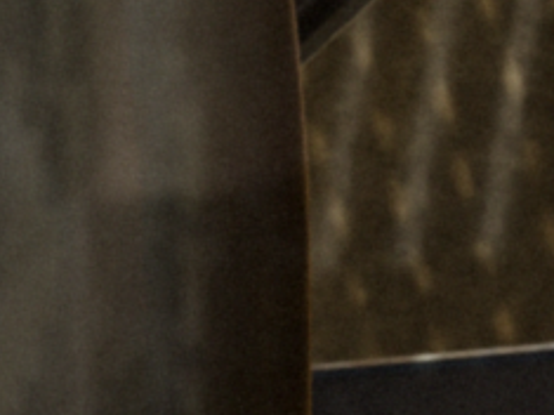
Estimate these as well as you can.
Is the surface at <232, 392> nearer to the point the photo was taken from than the surface at <543, 317>? Yes.
Give me the range from the camera to the surface at <361, 31>. Use cm. 59.6
I'm checking: the surface at <340, 371> further than 40 cm from the camera? No.
Need to know the nearer one: the surface at <526, 22> or the surface at <15, 163>. surface at <15, 163>
What distance separates the surface at <137, 265> from the camera, in cm? 10.6
The surface at <543, 317> and the surface at <15, 163>: distance, in cm? 47.7
